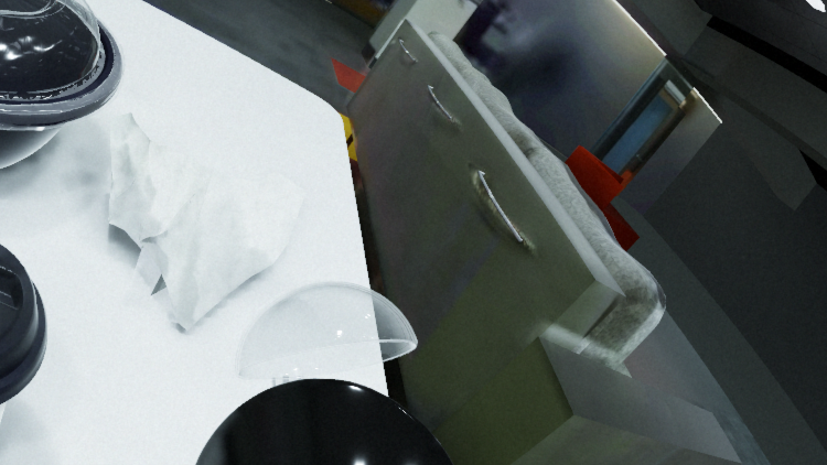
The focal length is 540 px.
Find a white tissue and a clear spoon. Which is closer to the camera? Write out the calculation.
White tissue: pixel (194, 237), depth ≈ 41.6 cm
Clear spoon: pixel (379, 332), depth ≈ 13.8 cm
Comparison: 13.8 < 41.6
Answer: clear spoon
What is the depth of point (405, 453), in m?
0.09
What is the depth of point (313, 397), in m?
0.10
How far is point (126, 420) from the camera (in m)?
0.27
